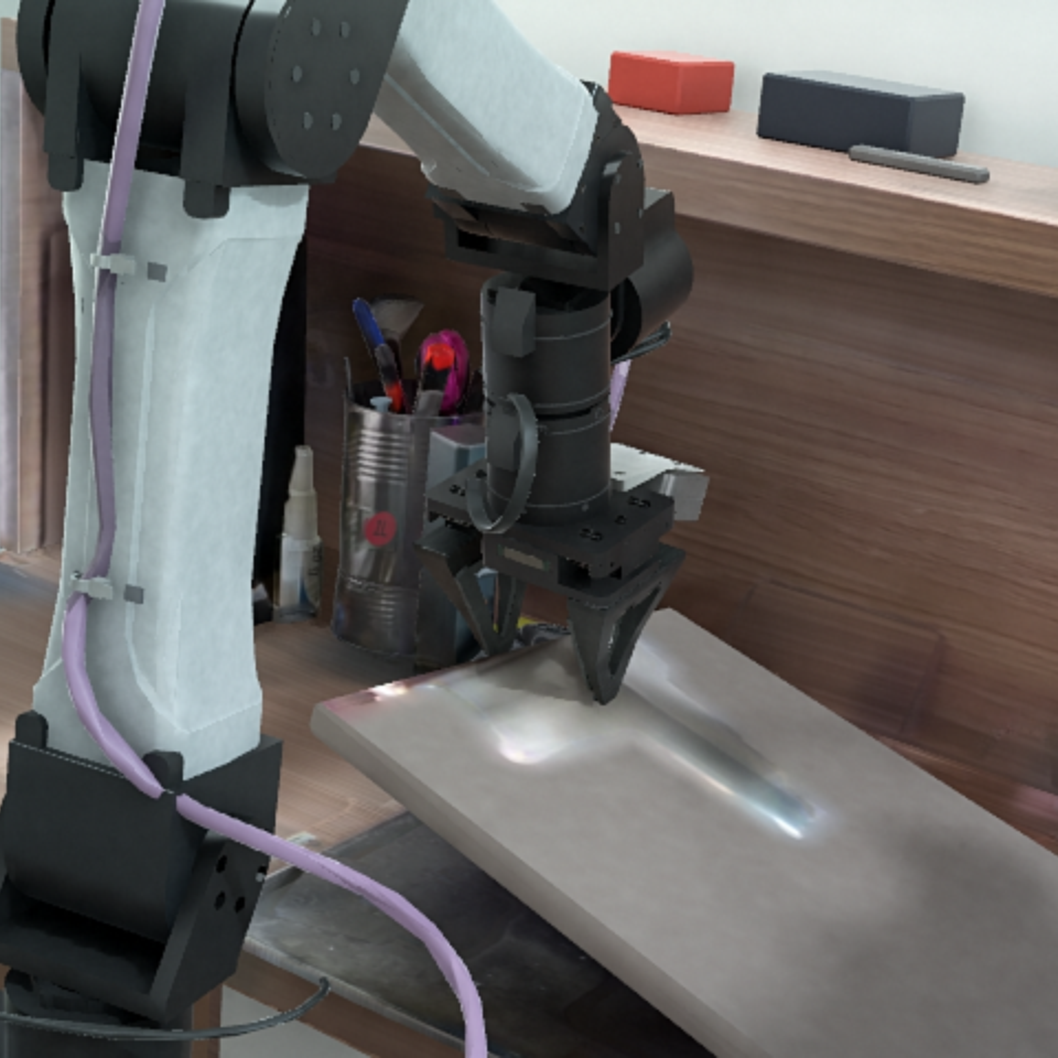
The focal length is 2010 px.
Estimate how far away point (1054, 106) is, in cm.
111.0
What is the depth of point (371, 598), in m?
1.24
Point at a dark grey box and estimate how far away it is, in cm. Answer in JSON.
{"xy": [785, 100], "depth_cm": 106.8}
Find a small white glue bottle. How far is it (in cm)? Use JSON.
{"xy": [303, 600], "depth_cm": 126.9}
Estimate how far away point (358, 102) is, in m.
0.63
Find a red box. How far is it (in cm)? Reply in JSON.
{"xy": [695, 89], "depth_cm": 114.4}
